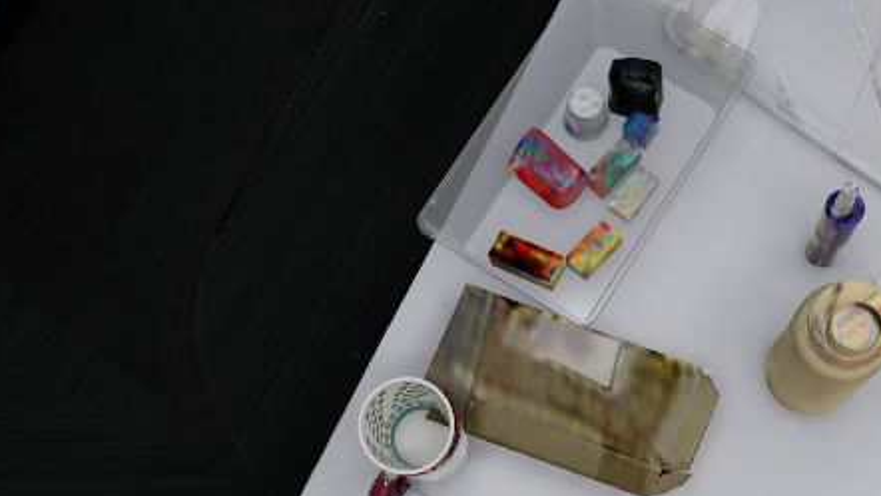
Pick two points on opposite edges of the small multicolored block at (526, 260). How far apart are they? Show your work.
Physical size ≈ 7.7 cm
Endpoints: (492, 245), (561, 275)
Apparent size = sqrt((561 - 492)^2 + (275 - 245)^2) = 75 px
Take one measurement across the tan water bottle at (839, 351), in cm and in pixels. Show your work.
Physical size ≈ 8.7 cm
Endpoints: (797, 310), (868, 380)
Apparent size = sqrt((868 - 797)^2 + (380 - 310)^2) = 100 px
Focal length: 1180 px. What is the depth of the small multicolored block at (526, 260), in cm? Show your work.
Distance from the camera = focal length * physical size / apparent size = 1180 * 7.7 / 75 = 121.1 cm
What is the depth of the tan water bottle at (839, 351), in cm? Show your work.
Distance from the camera = focal length * physical size / apparent size = 1180 * 8.7 / 100 = 102.7 cm
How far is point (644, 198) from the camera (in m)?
1.242
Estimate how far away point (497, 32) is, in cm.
213.7
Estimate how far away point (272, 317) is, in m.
2.033
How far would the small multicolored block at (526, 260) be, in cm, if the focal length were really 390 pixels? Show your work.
Distance from the camera = focal length * physical size / apparent size = 390 * 7.7 / 75 = 40.0 cm
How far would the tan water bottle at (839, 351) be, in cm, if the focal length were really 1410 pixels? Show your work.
Distance from the camera = focal length * physical size / apparent size = 1410 * 8.7 / 100 = 122.7 cm
